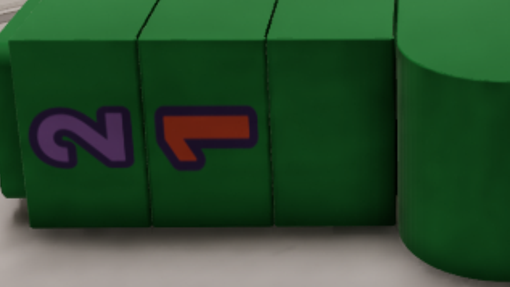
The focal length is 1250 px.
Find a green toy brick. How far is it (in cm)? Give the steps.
Position in the image: (214, 183)
Edges: (141, 99), (268, 99)
Size in the image = 268 - 141 = 127 px
Physical size ~ 1.9 cm
Distance from the camera = focal length * physical size / size in the image = 1250 * 1.9 / 127 = 18.7 cm
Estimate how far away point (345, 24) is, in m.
0.192
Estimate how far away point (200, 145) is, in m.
0.192
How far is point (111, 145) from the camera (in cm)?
19.2
